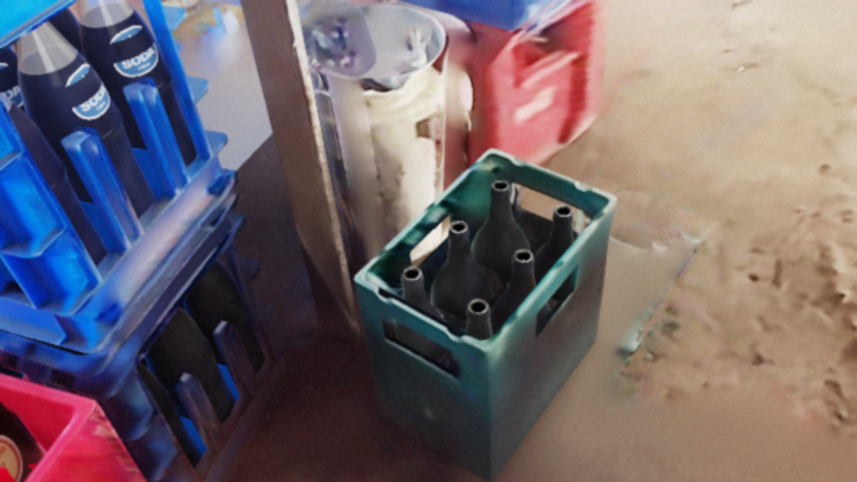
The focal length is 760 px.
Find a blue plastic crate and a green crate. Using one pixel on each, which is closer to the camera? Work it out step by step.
Blue plastic crate: at (85, 312), depth: about 76.9 cm
Green crate: at (473, 422), depth: about 96.5 cm
Compare the depths: 76.9 < 96.5
Answer: blue plastic crate
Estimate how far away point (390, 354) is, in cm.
99.3
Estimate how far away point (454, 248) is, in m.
1.017
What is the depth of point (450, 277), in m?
1.046
